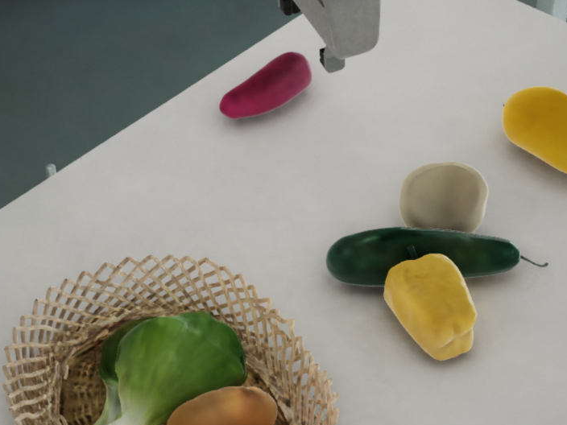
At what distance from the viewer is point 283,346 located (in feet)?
4.492

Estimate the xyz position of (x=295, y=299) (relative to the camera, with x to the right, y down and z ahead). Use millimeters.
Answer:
(11, 76, 1482)

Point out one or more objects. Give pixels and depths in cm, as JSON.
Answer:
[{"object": "mango", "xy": [541, 116], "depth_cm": 159.7}, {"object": "purple red sweet potato", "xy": [283, 76], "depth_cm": 167.3}, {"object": "basket", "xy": [60, 402], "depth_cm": 137.0}, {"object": "yellow vegetable", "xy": [422, 290], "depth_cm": 141.7}]

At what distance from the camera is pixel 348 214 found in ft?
5.152

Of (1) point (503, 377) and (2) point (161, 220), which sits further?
(2) point (161, 220)

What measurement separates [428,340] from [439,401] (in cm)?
5.2

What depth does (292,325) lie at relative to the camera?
1365 millimetres

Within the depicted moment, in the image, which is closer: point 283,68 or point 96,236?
point 96,236

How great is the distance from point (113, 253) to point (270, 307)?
20.3 cm

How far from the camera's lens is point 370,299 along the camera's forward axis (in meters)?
1.483

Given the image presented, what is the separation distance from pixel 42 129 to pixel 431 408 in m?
1.629

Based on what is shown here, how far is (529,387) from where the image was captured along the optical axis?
1.403 metres

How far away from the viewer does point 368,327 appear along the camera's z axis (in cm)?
145.6

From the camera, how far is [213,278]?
1501 millimetres

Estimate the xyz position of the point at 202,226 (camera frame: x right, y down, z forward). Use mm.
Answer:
(-74, 13, 1555)

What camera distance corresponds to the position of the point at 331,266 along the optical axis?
1474 mm

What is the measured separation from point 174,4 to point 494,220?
67.80 inches

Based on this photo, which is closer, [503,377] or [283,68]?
[503,377]
